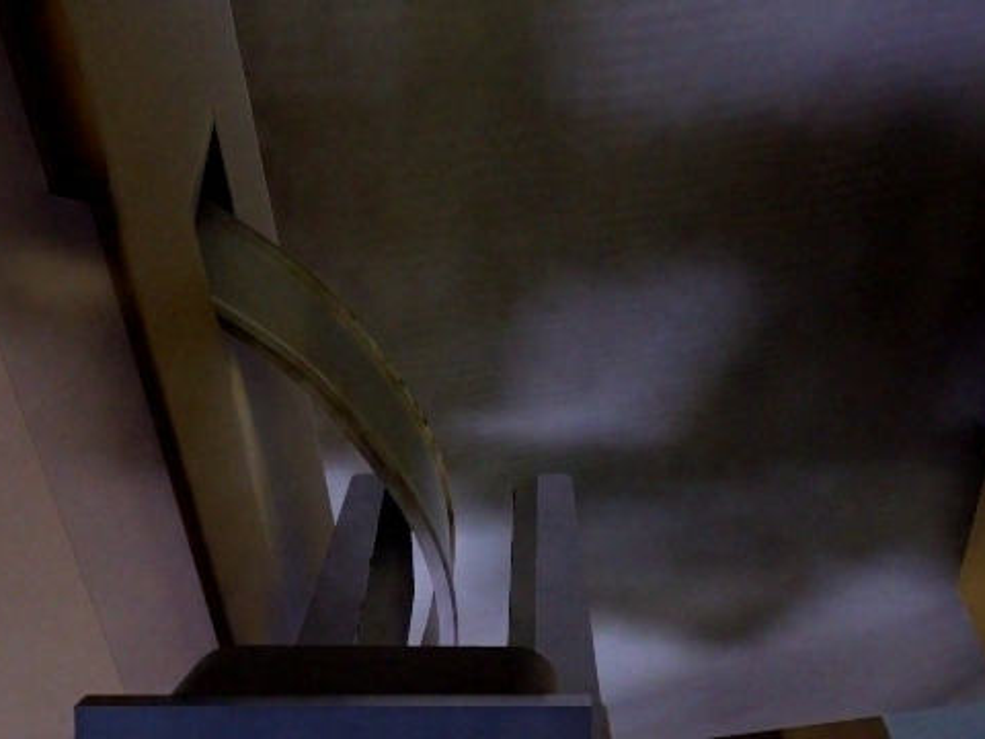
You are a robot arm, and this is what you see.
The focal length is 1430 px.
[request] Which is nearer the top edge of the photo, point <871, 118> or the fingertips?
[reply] Point <871, 118>.
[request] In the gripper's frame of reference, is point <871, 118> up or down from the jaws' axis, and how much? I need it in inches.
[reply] 0.5 inches up.
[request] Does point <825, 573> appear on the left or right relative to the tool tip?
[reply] Right.
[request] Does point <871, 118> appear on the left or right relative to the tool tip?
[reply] Right.
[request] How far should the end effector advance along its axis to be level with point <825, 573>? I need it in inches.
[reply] Around 7.7 inches.
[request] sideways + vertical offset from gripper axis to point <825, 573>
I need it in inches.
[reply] 3.7 inches right / 6.0 inches down.
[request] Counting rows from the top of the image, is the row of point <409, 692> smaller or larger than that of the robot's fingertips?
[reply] Larger.
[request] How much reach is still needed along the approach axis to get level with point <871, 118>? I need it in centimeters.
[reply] Around 13.0 centimeters.
